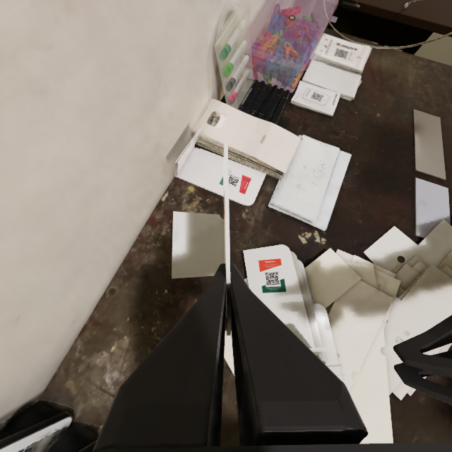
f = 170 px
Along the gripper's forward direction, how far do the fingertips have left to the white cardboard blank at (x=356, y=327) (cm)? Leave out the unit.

10.8

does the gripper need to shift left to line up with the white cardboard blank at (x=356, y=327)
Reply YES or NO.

NO.

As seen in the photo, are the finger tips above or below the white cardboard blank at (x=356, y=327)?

Above.

